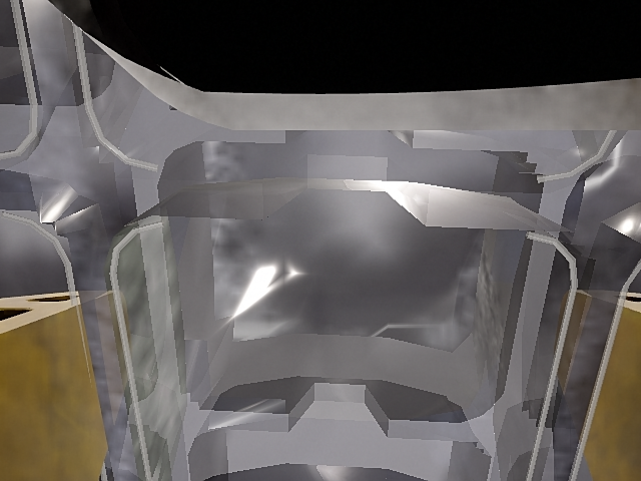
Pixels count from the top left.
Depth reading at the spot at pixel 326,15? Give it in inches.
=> 0.9 in.
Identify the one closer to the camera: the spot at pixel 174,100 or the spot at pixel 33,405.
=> The spot at pixel 174,100.
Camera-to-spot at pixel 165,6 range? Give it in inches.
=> 0.9 in.
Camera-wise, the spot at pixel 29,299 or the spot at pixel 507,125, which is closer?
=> The spot at pixel 507,125.
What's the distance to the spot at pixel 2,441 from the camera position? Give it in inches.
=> 2.8 in.
